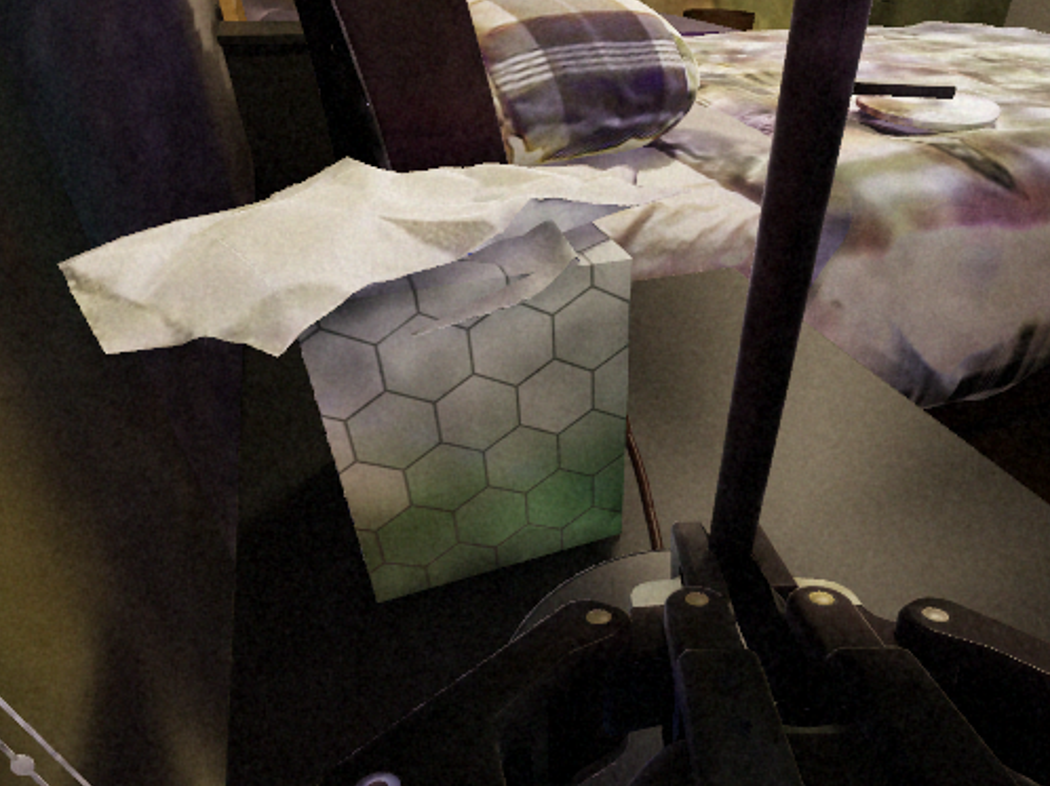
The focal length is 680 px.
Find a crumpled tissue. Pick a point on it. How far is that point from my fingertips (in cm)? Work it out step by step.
Where the fingertips would meet: at (715, 559), depth ~ 17.1 cm
Crumpled tissue: at (279, 249), depth ~ 19.3 cm
Forward = object depth - fingertip depth = 19.3 - 17.1 = 2.2 cm
Right of the fingertips ~ -12.0 cm
Down from the fingertips ~ -8.4 cm
Straight-line distance = sqrt(forward**2 + right**2 + down**2) = sqrt(2.2**2 + (-12.0)**2 + (-8.4)**2) = 14.8 cm
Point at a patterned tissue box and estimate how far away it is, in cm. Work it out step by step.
Position in the image: (448, 441)
Edges: (331, 452), (628, 363)
Size in pixels = sqrt((628 - 331)**2 + (452 - 363)**2) = 310 px
Actual size ~ 10.8 cm
Depth = focal length * actual size / size in pixels = 680 * 10.8 / 310 = 23.7 cm
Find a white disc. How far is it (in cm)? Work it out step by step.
Position in the image: (977, 116)
Edges: (862, 111), (999, 111)
Size in pixels = 999 - 862 = 137 px
Actual size ~ 19.9 cm
Depth = focal length * actual size / size in pixels = 680 * 19.9 / 137 = 98.8 cm
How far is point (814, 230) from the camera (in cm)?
10.2
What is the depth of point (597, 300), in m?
0.23
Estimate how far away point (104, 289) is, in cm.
20.1
